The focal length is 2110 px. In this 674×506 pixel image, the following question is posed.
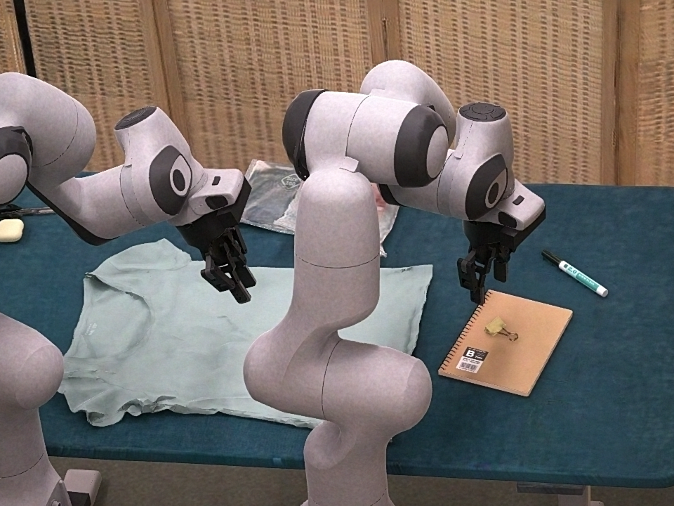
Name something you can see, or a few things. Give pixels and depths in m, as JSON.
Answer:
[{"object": "brown spiral notebook", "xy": [510, 364], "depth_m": 3.297}, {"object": "tripod stand", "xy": [18, 8], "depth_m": 3.990}]

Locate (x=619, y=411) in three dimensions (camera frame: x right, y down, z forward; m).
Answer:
(0.430, 0.241, 3.209)

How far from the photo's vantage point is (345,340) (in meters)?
2.782

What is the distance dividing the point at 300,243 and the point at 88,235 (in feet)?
1.555

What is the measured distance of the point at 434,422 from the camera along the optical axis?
3.220 metres

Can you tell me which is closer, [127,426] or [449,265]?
[127,426]

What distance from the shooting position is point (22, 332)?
9.307ft

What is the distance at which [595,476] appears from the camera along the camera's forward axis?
311.4cm

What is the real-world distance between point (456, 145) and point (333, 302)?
1.710 ft

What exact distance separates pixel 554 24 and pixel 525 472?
3.499ft

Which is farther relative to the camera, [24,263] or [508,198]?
[24,263]

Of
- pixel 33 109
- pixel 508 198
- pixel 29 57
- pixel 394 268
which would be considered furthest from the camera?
pixel 29 57

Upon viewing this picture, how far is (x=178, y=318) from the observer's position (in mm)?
3455

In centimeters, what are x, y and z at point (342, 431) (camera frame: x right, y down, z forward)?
(0.7, 23.4, 278.1)

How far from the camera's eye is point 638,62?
386.1 cm

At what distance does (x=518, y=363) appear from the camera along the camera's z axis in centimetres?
329.7

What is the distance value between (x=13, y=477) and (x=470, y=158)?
0.793 meters

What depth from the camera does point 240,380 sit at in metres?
3.322
